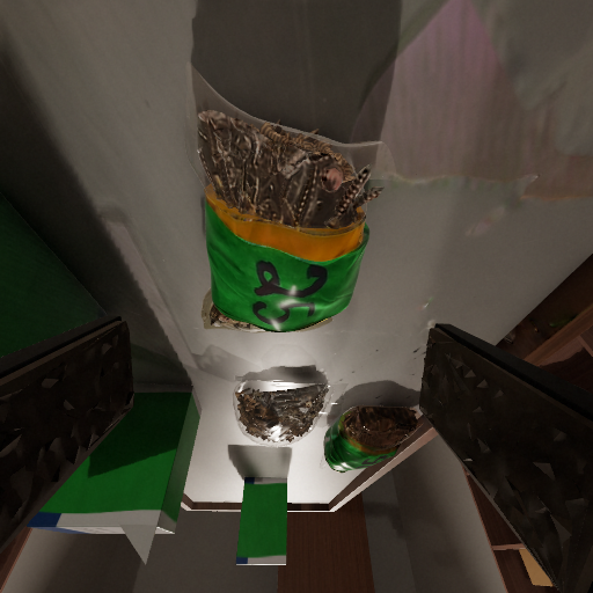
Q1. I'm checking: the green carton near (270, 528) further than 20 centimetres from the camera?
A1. yes

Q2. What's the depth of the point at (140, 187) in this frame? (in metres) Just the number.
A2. 0.137

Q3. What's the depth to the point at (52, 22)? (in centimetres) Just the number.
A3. 9.6

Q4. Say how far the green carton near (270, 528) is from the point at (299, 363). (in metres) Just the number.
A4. 0.478

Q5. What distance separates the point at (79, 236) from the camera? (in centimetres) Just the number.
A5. 15.8

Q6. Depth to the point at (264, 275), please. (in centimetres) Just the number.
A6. 11.4

